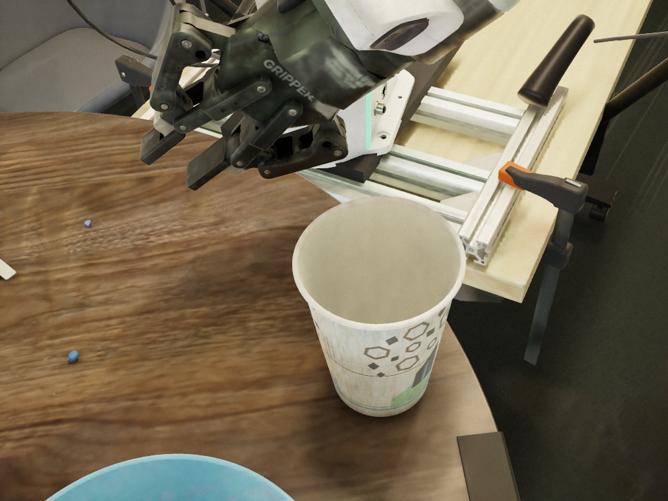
Question: At what distance from the camera does the paper cup @ (370, 273) appear? No need to be exact.
Answer: 44 centimetres.

Question: Give me the depth of the surface at (352, 259). No need to be exact.
Answer: 43 centimetres.

Question: What's the camera depth reading for the surface at (246, 443)? No need to be exact.
Answer: 43 centimetres.

Question: What's the camera's distance to the surface at (180, 350)? No need to be exact.
Answer: 48 centimetres.

